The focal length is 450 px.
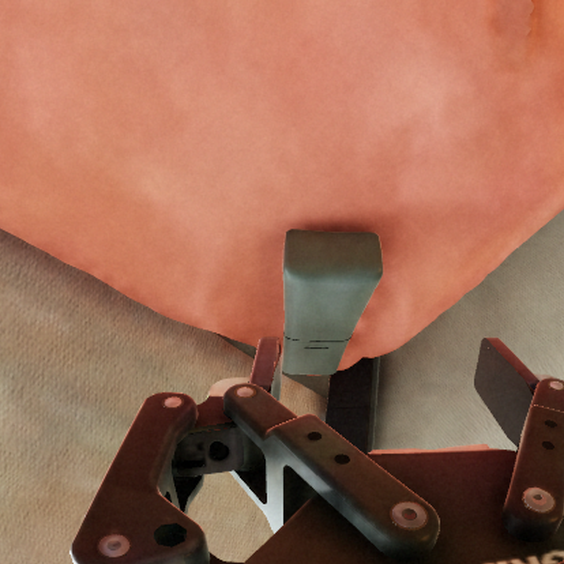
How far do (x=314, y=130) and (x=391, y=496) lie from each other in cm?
14.6

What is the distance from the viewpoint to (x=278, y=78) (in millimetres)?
159

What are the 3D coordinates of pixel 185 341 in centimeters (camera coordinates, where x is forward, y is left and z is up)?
(34.1, 7.5, -4.6)

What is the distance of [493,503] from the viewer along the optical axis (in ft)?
0.24

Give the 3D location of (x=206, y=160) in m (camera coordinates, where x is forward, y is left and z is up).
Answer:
(0.178, 0.031, 0.050)

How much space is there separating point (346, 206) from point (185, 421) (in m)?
0.14

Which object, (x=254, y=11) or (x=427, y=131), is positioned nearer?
(x=254, y=11)

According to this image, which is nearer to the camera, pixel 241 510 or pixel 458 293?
pixel 458 293

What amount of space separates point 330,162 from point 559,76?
134 mm

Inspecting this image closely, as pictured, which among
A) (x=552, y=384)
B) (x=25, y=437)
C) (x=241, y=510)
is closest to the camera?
(x=552, y=384)

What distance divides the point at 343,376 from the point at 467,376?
120 millimetres

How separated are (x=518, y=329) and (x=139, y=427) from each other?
1.128 ft

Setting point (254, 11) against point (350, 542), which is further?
point (254, 11)

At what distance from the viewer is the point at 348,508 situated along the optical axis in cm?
7.0

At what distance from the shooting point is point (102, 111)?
6.17 inches

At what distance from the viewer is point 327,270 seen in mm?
199

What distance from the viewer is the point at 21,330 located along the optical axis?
24.3 cm

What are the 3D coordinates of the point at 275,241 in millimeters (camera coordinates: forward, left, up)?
(220, 3, 20)

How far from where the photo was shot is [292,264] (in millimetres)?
198

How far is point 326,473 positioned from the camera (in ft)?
0.25

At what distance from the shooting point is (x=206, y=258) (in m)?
0.22

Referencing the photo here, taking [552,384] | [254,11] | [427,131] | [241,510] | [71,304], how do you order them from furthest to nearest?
[241,510], [71,304], [427,131], [254,11], [552,384]

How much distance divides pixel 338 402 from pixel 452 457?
0.33m
